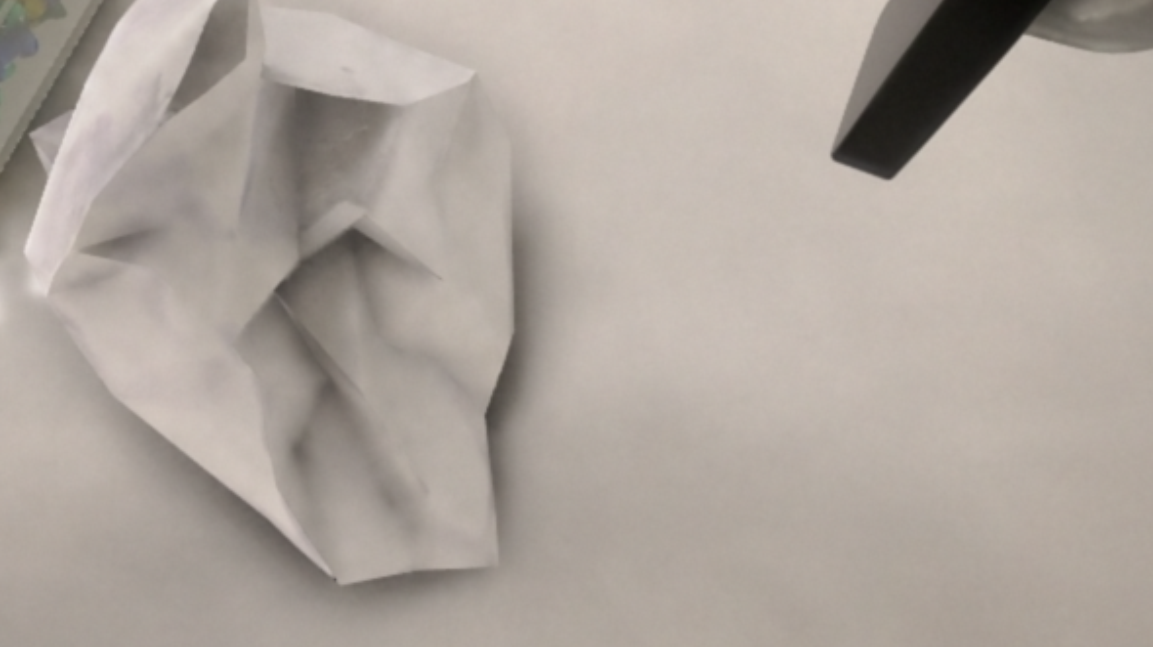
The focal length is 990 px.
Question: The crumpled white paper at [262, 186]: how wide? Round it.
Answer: Around 8 cm

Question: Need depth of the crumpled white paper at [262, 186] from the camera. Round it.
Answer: Around 17 cm

